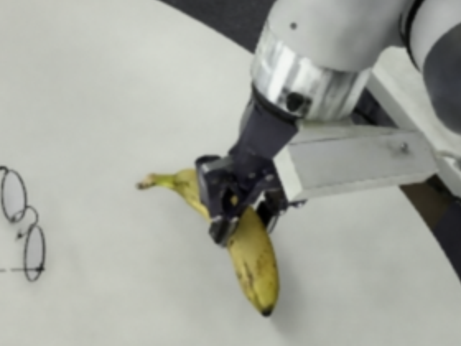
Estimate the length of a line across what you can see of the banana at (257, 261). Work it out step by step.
Real span ≈ 3.9 cm
Edge pixels: (233, 270), (274, 256)
Span in the image = √((274 − 233)² + (270 − 256)²) = 43 px
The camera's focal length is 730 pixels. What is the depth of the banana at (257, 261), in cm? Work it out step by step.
Depth = focal length × real span / span in the image = 730 × 3.9 / 43 = 66.2 cm
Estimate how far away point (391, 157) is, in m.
0.551
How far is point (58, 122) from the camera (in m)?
0.777
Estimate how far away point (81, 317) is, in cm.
62.2
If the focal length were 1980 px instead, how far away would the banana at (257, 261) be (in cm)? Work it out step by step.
Depth = focal length × real span / span in the image = 1980 × 3.9 / 43 = 179.6 cm
